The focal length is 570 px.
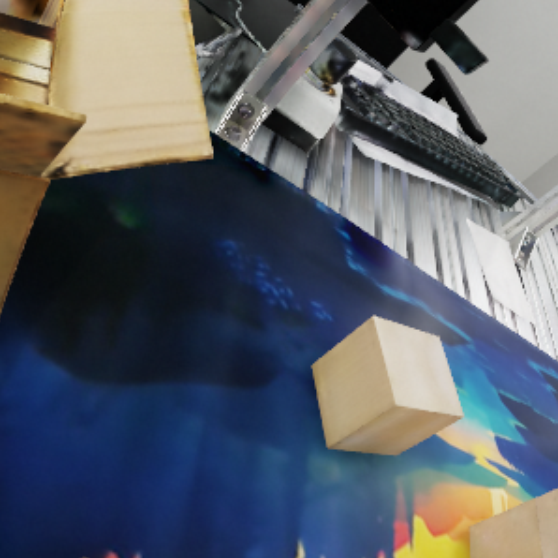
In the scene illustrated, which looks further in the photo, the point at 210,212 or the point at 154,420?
the point at 210,212

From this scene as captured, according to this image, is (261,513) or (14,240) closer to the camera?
(14,240)

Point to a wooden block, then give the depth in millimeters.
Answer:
(366,379), 310 millimeters

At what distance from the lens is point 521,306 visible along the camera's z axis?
614mm

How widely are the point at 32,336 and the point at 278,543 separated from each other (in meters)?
0.16

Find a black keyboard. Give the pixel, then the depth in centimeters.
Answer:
(382,111), 61.3 centimeters

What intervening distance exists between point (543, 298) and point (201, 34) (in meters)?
0.52

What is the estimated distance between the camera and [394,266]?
1.587 feet

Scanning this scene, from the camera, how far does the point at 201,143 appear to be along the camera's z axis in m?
0.19

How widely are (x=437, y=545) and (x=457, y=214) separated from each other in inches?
16.93

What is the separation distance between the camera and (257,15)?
64.9cm

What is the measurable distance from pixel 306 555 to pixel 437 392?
0.12m

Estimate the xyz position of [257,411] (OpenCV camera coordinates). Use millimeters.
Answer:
(-13, 73, 311)

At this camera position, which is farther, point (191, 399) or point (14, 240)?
point (191, 399)

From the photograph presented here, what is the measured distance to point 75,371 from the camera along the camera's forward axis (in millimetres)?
261

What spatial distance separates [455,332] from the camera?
48.7 cm

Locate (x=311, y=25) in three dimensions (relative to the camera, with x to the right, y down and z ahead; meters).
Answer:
(0.019, -0.190, 0.400)

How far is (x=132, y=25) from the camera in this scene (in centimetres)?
22.6

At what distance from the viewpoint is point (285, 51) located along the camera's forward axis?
41.8 centimetres
